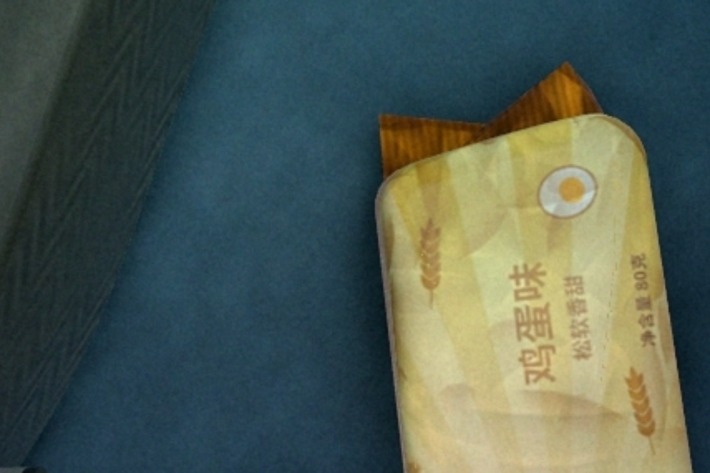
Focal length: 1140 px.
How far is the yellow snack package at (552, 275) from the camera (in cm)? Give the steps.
True span ≈ 5.8 cm
Edge pixels: (385, 294), (661, 263)
Apparent span = √((661 − 385)² + (294 − 263)²) = 278 px
Distance from the camera = focal length × true span / apparent span = 1140 × 5.8 / 278 = 23.8 cm
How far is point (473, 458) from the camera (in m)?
0.23
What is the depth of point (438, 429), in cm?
23.2
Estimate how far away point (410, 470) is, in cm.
23.4
